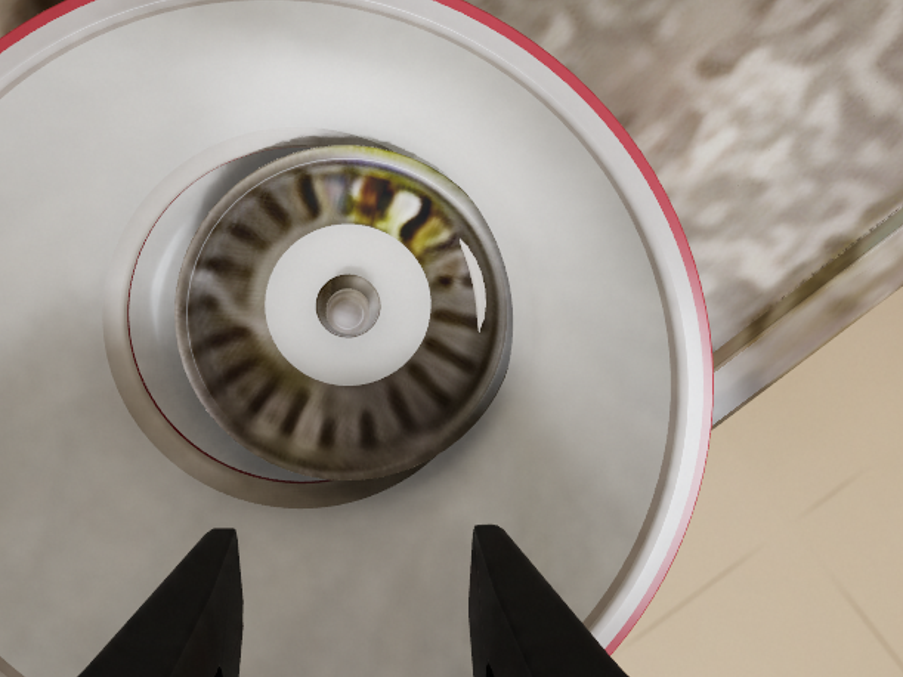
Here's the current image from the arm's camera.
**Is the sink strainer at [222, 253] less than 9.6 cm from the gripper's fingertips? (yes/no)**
No

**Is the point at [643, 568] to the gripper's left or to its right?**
With the gripper as reference, the point at [643, 568] sits to the right.

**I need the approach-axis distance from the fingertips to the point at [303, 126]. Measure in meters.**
Moving straight along its axis, the tool tip reaches the level of the point at [303, 126] after 0.130 m.

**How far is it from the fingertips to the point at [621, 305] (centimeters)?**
The Euclidean distance from the gripper fingertips to the point at [621, 305] is 9.0 cm.

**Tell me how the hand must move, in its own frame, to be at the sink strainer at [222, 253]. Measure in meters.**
The fingertips will meet the sink strainer at [222, 253] after a gripper-frame move of 0.034 m to the left, 0.017 m down and 0.122 m forward.

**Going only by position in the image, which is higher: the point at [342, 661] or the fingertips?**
In the image, the fingertips appear higher than the point at [342, 661].

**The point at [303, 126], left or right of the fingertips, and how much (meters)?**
The TCP must translate sideways to align with the point at [303, 126], by 0.013 m to the left.

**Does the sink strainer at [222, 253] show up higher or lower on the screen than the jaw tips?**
In the picture, the sink strainer at [222, 253] appears higher than the jaw tips.

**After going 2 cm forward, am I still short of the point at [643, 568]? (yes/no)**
Yes

